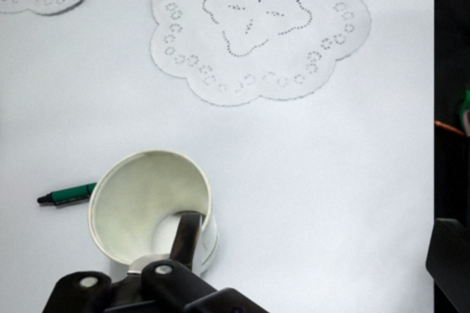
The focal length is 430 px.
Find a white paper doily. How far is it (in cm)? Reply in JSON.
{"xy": [202, 32], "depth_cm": 48.2}
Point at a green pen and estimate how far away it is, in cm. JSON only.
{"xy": [55, 197], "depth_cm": 42.2}
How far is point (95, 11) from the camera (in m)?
0.521
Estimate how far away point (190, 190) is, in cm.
36.0
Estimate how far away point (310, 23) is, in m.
0.464
